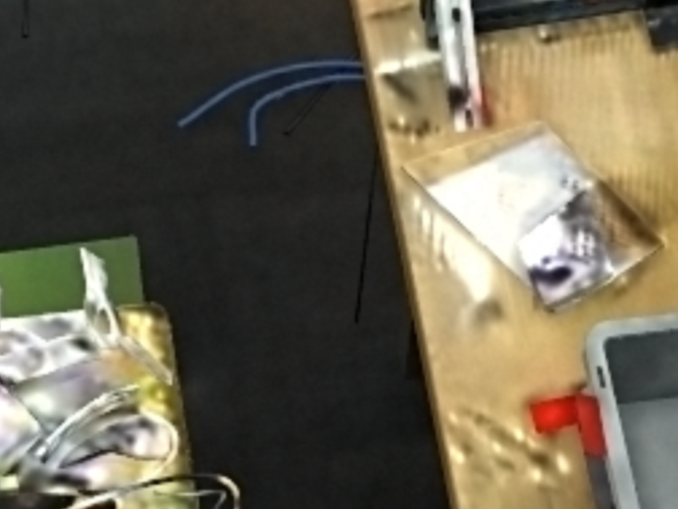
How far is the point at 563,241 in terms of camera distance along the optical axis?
175.42 inches

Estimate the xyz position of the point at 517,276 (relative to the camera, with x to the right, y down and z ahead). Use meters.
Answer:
(0.164, 0.020, 4.453)

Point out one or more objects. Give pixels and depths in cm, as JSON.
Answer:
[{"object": "flat printed packet", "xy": [569, 241], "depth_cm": 445.6}, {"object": "flat rectangular packet", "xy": [493, 189], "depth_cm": 449.9}]

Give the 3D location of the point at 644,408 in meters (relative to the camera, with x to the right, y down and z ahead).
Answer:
(0.275, 0.138, 4.389)

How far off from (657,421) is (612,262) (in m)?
0.169

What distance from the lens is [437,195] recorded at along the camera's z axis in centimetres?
449.3

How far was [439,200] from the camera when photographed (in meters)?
4.490

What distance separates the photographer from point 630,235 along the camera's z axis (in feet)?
14.702

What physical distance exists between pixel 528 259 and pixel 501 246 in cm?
3.6

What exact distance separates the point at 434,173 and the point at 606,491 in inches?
14.34

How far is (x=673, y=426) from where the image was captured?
4.380 meters

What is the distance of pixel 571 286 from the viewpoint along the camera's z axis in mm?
4431

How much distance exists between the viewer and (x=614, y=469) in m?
4.221

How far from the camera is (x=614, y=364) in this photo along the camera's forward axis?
4.331 meters
